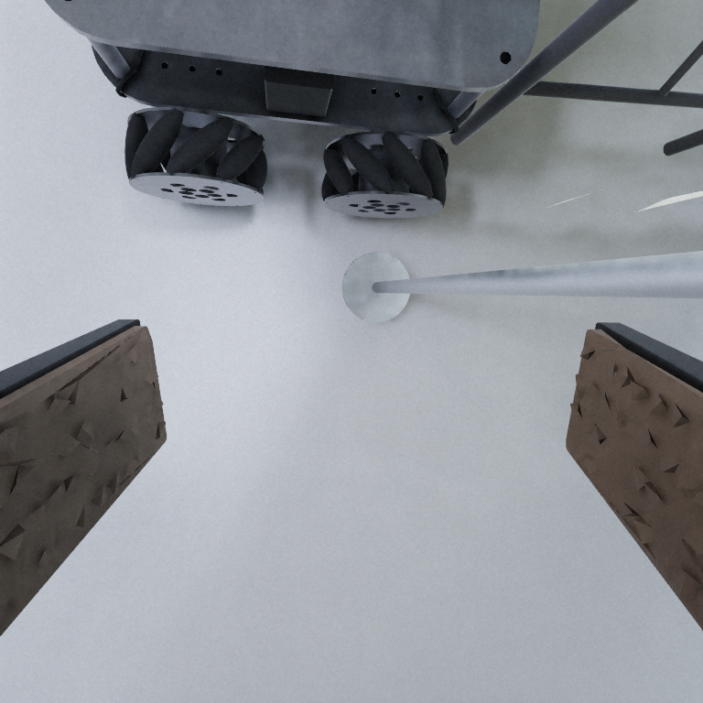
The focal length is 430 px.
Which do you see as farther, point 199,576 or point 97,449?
point 199,576

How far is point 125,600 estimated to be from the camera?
76.1cm

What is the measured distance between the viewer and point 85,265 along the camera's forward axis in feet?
2.23

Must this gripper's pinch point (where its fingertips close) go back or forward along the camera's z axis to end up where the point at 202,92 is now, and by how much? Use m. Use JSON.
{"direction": "forward", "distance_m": 0.457}

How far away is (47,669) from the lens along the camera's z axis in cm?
75.5

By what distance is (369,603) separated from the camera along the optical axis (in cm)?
84.1

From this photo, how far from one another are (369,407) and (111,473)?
0.72m

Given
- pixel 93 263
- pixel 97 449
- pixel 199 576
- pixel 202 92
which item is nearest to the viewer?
pixel 97 449

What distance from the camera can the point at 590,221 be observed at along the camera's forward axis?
80.9 cm

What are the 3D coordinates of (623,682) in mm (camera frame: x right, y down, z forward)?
(610, 741, 973)

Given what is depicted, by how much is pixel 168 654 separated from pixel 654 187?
1.25 metres

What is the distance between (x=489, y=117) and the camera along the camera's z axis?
2.067 ft

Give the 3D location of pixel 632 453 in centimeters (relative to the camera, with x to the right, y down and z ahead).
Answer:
(4.1, 1.5, 6.3)

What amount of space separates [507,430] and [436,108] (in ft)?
1.89

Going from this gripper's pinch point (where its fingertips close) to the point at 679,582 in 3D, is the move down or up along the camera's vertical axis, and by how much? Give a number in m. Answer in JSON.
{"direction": "down", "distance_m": 0.021}

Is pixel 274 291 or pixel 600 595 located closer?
pixel 274 291

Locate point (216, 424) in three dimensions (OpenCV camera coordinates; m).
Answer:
(-0.232, 0.125, 0.746)

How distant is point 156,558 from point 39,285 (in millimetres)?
495

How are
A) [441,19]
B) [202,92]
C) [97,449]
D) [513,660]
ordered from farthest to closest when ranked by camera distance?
[513,660] > [202,92] > [441,19] > [97,449]

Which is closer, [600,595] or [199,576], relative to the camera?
[199,576]

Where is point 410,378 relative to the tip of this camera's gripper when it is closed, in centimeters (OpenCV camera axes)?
(10.6, 4.2, 70.9)

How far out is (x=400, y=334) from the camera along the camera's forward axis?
77.8cm

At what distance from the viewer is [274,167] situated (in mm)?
705

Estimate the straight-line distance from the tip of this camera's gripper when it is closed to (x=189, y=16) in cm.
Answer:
48.1

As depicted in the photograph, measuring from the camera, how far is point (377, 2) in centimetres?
43.1

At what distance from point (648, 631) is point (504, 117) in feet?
3.68

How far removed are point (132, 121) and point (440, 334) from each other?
0.56 metres
